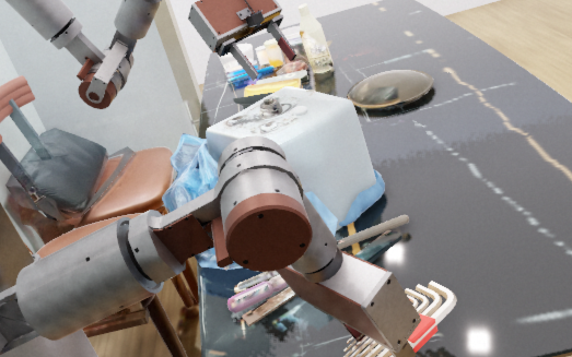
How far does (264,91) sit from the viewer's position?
5.188ft

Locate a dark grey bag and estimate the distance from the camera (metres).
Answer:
[59,176], 1.998 metres

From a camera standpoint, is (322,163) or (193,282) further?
(193,282)

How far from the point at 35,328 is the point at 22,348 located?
0.553 meters

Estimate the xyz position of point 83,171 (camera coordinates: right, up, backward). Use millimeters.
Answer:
(-760, 25, -2064)

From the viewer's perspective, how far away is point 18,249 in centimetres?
94.1

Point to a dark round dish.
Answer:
(410, 90)

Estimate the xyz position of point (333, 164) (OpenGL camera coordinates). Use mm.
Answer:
(77, 23, -939)

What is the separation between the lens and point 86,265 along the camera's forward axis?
1.464 feet

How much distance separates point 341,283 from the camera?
0.543 metres

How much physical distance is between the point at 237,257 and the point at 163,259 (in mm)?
69

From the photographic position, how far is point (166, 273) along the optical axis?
45.6 centimetres

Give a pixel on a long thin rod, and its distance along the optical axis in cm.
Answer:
(365, 235), 91.4 cm

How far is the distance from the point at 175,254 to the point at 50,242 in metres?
1.458

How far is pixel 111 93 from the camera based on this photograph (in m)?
1.173

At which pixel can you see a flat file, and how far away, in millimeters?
[259,314], 831 millimeters

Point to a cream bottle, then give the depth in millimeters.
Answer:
(320, 51), 1611 millimeters

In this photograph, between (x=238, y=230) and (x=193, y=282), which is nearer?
(x=238, y=230)

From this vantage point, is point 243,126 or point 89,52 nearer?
point 243,126

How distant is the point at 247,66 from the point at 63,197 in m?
1.180

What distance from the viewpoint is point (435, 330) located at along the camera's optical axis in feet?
2.209

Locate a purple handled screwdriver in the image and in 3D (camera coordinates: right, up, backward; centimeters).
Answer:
(280,284), at (-0.9, -16.4, -86.3)

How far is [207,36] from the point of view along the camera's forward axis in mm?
1015
